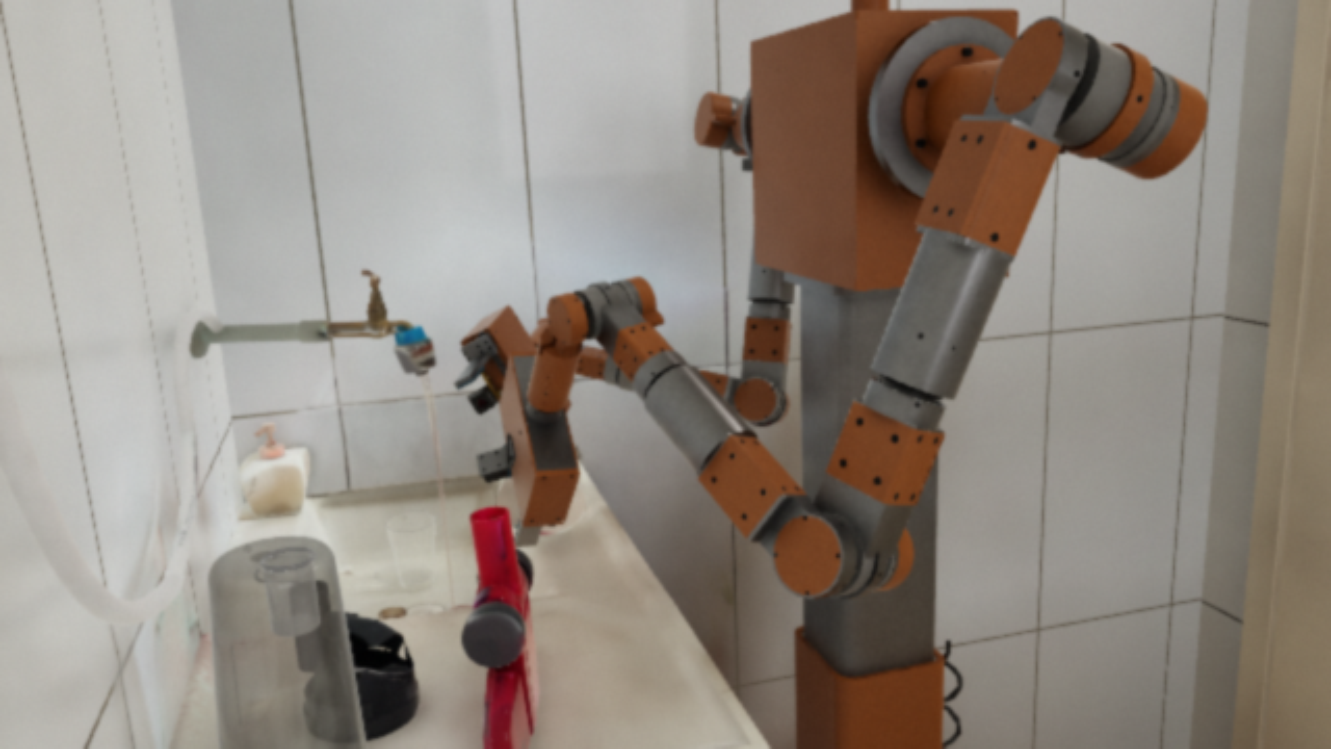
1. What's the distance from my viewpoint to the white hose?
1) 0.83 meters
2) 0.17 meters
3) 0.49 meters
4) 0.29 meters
3) 0.49 meters
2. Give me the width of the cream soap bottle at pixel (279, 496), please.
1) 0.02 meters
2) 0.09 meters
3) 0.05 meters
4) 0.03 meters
2) 0.09 meters
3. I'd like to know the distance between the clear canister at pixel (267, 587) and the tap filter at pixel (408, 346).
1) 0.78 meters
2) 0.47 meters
2) 0.47 meters
